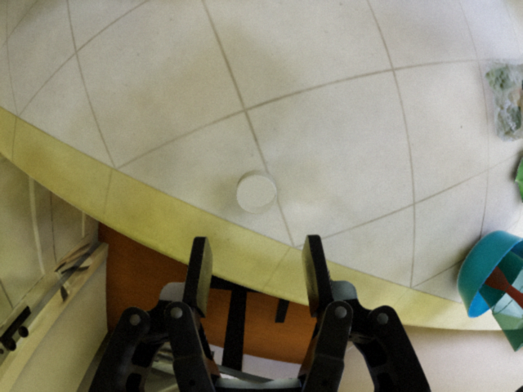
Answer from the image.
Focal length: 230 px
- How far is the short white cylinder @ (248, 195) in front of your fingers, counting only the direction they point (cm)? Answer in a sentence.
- Measured along the approach axis, the fingertips are short of the short white cylinder @ (248, 195) by 3.2 cm.
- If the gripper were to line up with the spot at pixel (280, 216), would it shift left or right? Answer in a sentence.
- Relative to my fingers, the spot at pixel (280, 216) is on my right.
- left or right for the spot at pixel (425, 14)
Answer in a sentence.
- Relative to the gripper, the spot at pixel (425, 14) is on the right.
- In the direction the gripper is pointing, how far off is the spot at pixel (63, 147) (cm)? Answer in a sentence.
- Along the gripper's pointing direction, the spot at pixel (63, 147) lies ahead of the fingertips by 5.9 cm.
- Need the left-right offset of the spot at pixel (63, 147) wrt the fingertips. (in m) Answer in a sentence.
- In the left-right direction, the spot at pixel (63, 147) is displaced from the claw by 0.170 m to the left.
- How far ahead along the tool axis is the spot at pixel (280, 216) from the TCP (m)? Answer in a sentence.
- For the fingertips to be even with the spot at pixel (280, 216), the arm must advance 0.037 m.
